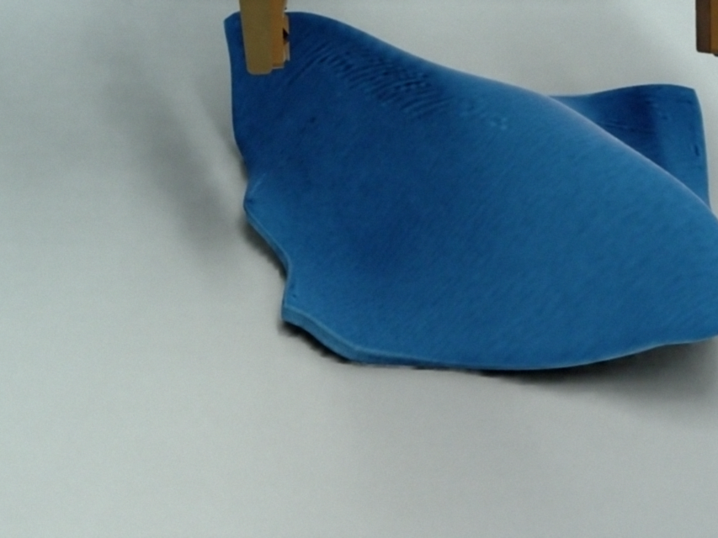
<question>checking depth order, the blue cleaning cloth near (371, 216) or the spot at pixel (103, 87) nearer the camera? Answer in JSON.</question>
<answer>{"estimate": "blue cleaning cloth near (371, 216)"}</answer>
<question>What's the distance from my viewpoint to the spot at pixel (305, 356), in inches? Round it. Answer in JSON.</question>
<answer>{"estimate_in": 15}</answer>
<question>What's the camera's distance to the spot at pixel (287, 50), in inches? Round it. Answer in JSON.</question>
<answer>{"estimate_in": 15}</answer>
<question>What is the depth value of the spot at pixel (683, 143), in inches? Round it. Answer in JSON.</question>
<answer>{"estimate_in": 17}</answer>
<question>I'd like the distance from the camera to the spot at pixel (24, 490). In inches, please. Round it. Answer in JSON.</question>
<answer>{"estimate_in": 14}</answer>
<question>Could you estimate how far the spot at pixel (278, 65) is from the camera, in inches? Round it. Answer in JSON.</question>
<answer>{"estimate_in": 15}</answer>
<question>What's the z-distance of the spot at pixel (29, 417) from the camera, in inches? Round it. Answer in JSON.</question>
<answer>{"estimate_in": 14}</answer>
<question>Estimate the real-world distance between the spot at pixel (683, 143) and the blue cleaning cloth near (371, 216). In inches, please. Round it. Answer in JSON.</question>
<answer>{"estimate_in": 3}</answer>
